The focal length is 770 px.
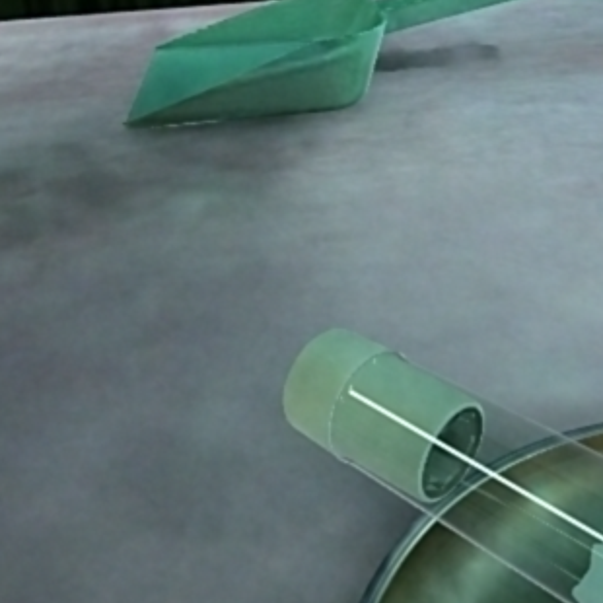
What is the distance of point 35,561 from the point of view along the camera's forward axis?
0.14 meters

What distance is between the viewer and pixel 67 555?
14.1 centimetres

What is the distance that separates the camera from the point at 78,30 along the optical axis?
49.7 cm

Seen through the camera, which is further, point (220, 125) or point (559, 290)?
point (220, 125)

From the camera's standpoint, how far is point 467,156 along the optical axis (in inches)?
11.54

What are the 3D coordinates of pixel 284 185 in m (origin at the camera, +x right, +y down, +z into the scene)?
(-0.006, -0.042, 0.280)

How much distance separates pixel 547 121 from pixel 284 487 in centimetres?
22.3

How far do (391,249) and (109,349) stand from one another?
90 millimetres

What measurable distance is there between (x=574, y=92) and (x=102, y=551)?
29.4cm

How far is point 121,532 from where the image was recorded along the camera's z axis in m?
0.15

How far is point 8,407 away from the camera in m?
0.18

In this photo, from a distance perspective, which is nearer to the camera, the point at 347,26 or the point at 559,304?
the point at 559,304

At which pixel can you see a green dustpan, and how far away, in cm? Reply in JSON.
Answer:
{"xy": [226, 61], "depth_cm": 42.4}

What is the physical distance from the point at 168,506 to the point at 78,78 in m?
0.33

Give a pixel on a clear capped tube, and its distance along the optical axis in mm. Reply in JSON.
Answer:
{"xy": [561, 516], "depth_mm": 104}

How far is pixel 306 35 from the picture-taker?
1.474ft

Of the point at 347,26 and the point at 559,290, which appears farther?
the point at 347,26

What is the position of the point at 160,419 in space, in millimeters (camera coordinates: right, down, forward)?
(-32, 26, 173)

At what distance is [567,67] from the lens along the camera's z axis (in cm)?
38.1
